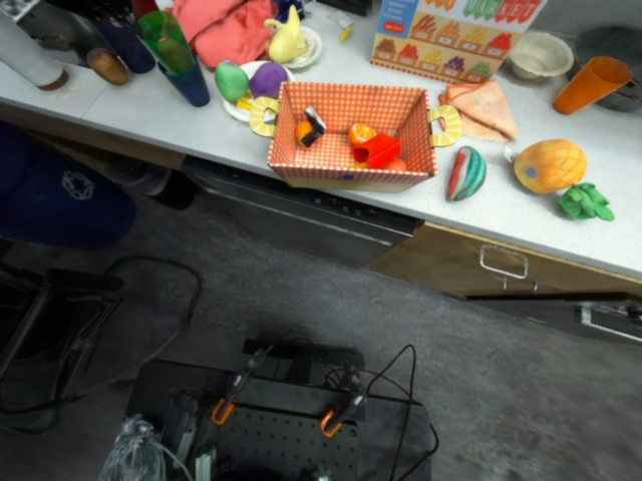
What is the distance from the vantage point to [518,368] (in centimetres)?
109.3

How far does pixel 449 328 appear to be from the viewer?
115.1 centimetres

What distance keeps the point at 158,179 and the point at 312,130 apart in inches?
42.81

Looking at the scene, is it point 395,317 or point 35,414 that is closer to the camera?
point 35,414

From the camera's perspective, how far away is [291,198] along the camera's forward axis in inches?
18.78

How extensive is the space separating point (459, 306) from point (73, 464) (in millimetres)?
2159

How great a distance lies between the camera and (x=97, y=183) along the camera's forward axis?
1120 millimetres

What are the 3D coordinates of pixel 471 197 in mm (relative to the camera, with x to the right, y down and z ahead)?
(306, -86, 406)

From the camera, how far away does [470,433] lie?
39.83 inches

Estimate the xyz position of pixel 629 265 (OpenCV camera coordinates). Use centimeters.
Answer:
(56.5, 4.5, 36.6)

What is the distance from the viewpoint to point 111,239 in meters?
1.25

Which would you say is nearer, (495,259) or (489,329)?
(495,259)

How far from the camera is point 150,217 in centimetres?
134.5

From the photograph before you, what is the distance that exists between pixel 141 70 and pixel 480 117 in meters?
0.81

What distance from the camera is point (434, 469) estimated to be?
3.187ft

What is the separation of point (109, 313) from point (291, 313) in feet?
2.51

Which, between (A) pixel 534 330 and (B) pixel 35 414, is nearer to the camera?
(B) pixel 35 414
